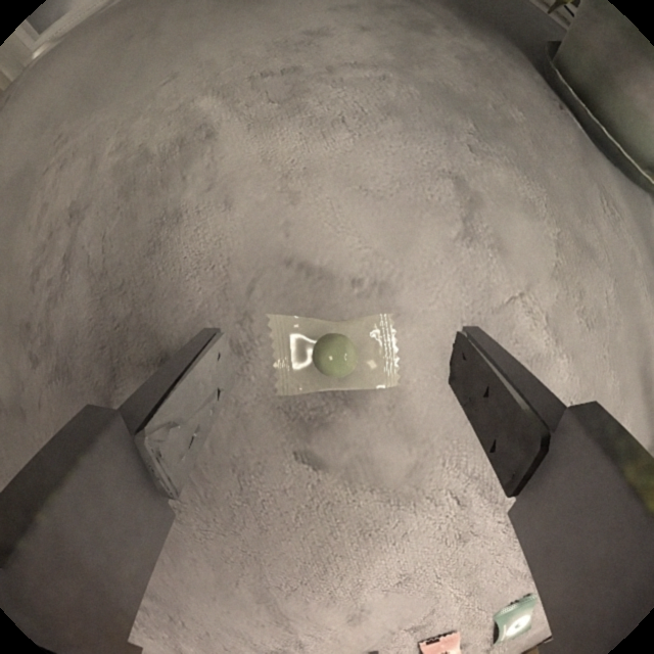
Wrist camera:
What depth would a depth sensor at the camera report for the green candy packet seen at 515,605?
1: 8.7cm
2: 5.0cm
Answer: 1
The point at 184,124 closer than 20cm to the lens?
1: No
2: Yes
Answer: 2
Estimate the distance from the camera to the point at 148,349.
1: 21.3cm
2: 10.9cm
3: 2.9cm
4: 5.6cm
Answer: 2
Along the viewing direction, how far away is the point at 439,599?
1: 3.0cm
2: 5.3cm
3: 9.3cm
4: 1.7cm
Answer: 3
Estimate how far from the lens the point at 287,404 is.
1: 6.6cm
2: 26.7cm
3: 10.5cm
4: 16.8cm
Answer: 3
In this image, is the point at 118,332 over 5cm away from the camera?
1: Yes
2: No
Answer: 1
